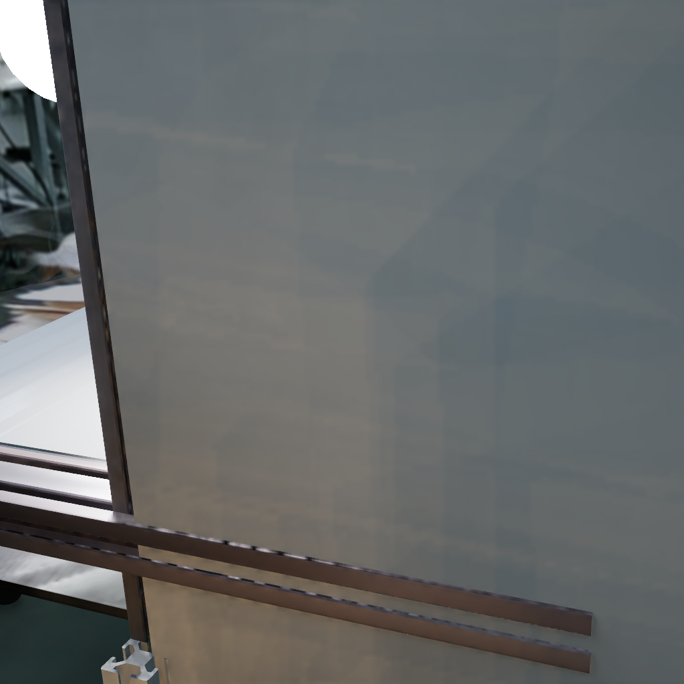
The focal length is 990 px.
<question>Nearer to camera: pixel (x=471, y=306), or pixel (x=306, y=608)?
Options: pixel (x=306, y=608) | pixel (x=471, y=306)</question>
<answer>pixel (x=471, y=306)</answer>
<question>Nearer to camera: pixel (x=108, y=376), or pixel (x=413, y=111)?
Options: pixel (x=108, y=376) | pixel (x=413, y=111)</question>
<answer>pixel (x=413, y=111)</answer>
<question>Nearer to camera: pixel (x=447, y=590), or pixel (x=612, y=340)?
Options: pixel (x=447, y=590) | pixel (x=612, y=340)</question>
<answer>pixel (x=612, y=340)</answer>
